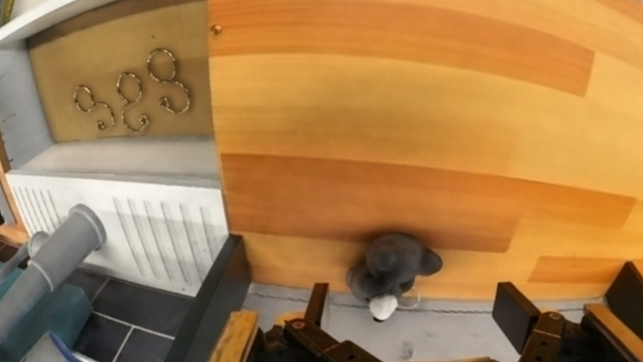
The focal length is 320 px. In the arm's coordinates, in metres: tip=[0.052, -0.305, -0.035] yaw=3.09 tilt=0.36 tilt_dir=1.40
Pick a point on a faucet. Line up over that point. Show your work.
Faucet: at (81, 223)
Going straight down, the gripper lands at: (407, 253)
Offset right in the picture ≈ -0.276 m
Offset up in the picture ≈ 0.000 m
Picture right, in the arm's axes = (cos(yaw), sin(yaw)) = (cos(3.09), sin(3.09)) = (-0.999, 0.052)
Picture up, in the arm's axes = (-sin(yaw), cos(yaw)) = (-0.052, -0.999)
Move = offset right · picture right + offset up · picture up = -0.276 · (-0.999, 0.052) + 0.000 · (-0.052, -0.999) = (0.276, -0.014) m
New position = tip + move = (0.052, -0.305) + (0.276, -0.014) = (0.328, -0.319) m
Distance to move = √(0.276² + (-0.014)²) = 0.276 m
Already lined up (within 0.02 m)? 0.276 ≥ 0.02, so no
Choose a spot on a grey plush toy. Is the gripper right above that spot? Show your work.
Grey plush toy: at (382, 281)
Going straight down, the gripper lands at: (407, 253)
Offset right in the picture ≈ -0.014 m
Offset up in the picture ≈ -0.015 m
Picture right, in the arm's axes = (cos(yaw), sin(yaw)) = (cos(3.09), sin(3.09)) = (-0.999, 0.052)
Picture up, in the arm's axes = (-sin(yaw), cos(yaw)) = (-0.052, -0.999)
Move = offset right · picture right + offset up · picture up = -0.014 · (-0.999, 0.052) + (-0.015) · (-0.052, -0.999) = (0.015, 0.014) m
New position = tip + move = (0.052, -0.305) + (0.015, 0.014) = (0.067, -0.291) m
Distance to move = √(0.015² + 0.014²) = 0.021 m
Lined up (within 0.02 m)? 0.021 ≥ 0.02, so no
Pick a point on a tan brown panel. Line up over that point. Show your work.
Tan brown panel: at (81, 38)
Going straight down, the gripper lands at: (407, 253)
Offset right in the picture ≈ -0.329 m
Offset up in the picture ≈ 0.159 m
Picture right, in the arm's axes = (cos(yaw), sin(yaw)) = (cos(3.09), sin(3.09)) = (-0.999, 0.052)
Picture up, in the arm's axes = (-sin(yaw), cos(yaw)) = (-0.052, -0.999)
Move = offset right · picture right + offset up · picture up = -0.329 · (-0.999, 0.052) + 0.159 · (-0.052, -0.999) = (0.320, -0.176) m
New position = tip + move = (0.052, -0.305) + (0.320, -0.176) = (0.372, -0.481) m
Distance to move = √(0.320² + (-0.176)²) = 0.365 m
Already lined up (within 0.02 m)? 0.365 ≥ 0.02, so no
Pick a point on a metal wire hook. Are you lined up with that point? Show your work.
Metal wire hook: at (173, 59)
Going straight down, the gripper lands at: (407, 253)
Offset right in the picture ≈ -0.207 m
Offset up in the picture ≈ 0.111 m
Picture right, in the arm's axes = (cos(yaw), sin(yaw)) = (cos(3.09), sin(3.09)) = (-0.999, 0.052)
Picture up, in the arm's axes = (-sin(yaw), cos(yaw)) = (-0.052, -0.999)
Move = offset right · picture right + offset up · picture up = -0.207 · (-0.999, 0.052) + 0.111 · (-0.052, -0.999) = (0.201, -0.122) m
New position = tip + move = (0.052, -0.305) + (0.201, -0.122) = (0.253, -0.427) m
Distance to move = √(0.201² + (-0.122)²) = 0.235 m
Lined up (within 0.02 m)? 0.235 ≥ 0.02, so no
